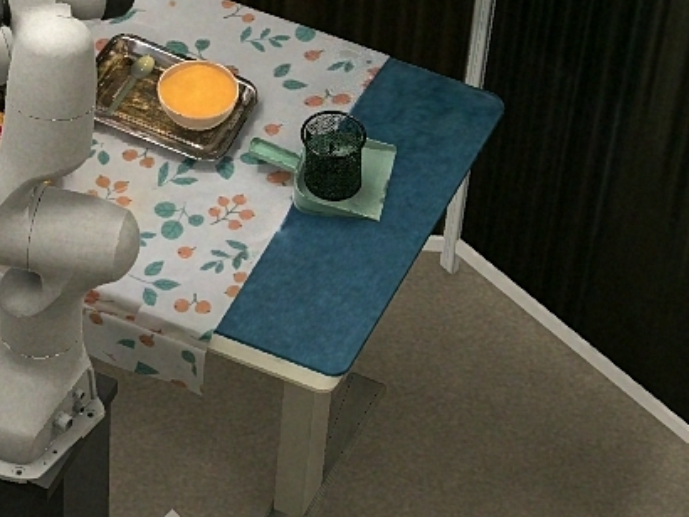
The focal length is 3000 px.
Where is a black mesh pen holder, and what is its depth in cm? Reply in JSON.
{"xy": [335, 175], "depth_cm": 426.6}
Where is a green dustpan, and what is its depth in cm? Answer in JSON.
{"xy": [378, 170], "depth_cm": 435.0}
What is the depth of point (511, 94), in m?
4.793
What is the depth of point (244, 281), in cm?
420.1
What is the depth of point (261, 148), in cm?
432.5
